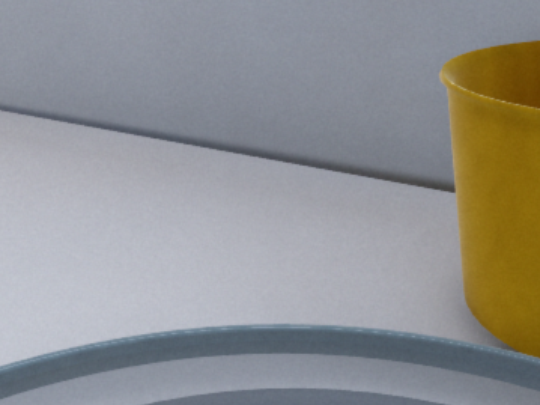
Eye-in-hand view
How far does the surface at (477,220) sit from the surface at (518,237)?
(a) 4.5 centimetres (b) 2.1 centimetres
(b) 2.1 centimetres
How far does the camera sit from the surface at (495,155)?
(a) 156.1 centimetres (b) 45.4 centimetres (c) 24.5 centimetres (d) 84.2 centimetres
(c) 24.5 centimetres
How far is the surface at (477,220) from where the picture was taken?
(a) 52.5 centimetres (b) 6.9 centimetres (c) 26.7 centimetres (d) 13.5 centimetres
(c) 26.7 centimetres
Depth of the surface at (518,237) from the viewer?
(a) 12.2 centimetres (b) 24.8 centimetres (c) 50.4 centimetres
(b) 24.8 centimetres
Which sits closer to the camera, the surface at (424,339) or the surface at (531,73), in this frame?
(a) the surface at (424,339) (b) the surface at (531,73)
(a) the surface at (424,339)
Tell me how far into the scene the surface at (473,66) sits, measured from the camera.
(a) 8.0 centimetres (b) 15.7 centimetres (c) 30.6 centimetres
(c) 30.6 centimetres
